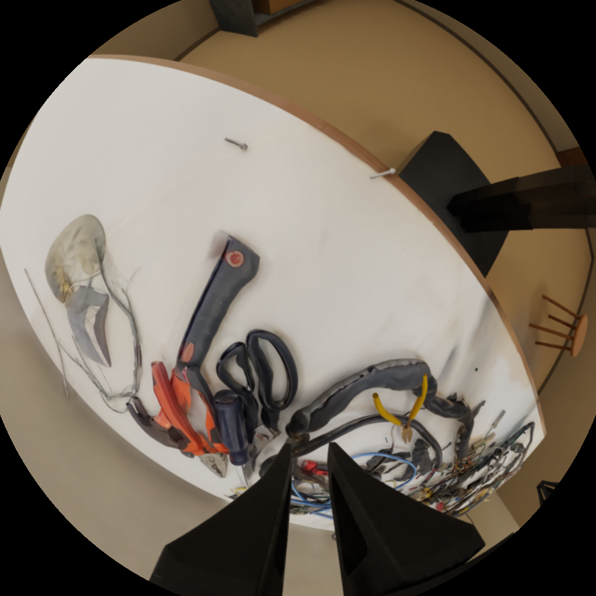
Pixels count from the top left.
Operator: What's the distance to the orange handled combination pliers seen at (219, 456) from the camera position, in inches? Answer in JSON.
Robot: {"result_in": 8.6}
Operator: What's the left-right separation from the fingertips to the black handled scissors seen at (243, 353), in inches? Answer in JSON. Use signs: + is right.
Robot: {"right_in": -2.1}
Operator: Compute the x-y correction (tool frame, no approach) needed to point the gripper at the orange handled combination pliers seen at (219, 456). Use inches. Answer in JSON. Positive means right and down.
Robot: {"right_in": -4.2, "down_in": 5.6}
